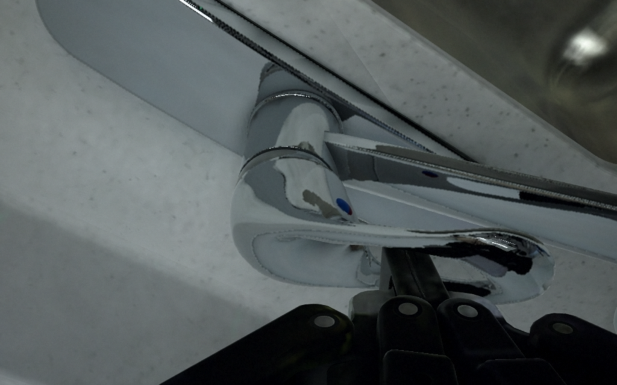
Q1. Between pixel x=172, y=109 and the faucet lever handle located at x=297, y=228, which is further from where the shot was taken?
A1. pixel x=172, y=109

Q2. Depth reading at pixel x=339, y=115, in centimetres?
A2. 27.1

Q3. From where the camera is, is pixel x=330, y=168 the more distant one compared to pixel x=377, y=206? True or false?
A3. False.

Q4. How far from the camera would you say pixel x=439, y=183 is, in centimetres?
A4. 21.6

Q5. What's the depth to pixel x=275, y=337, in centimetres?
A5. 11.2

